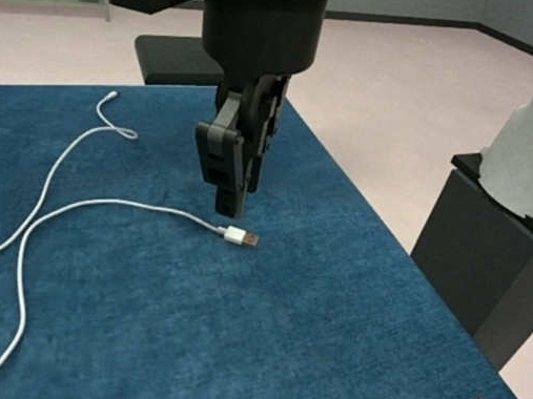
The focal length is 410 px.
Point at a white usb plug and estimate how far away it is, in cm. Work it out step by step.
Position in the image: (231, 236)
Edge pixels: (217, 229), (256, 242)
Size in pixels = √((256 − 217)² + (242 − 229)²) = 41 px
Actual size ≈ 3.7 cm
Distance from the camera = focal length × actual size / size in pixels = 410 × 3.7 / 41 = 37.0 cm
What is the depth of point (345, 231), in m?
0.399
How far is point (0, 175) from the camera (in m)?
0.385
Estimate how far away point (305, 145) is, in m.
0.523
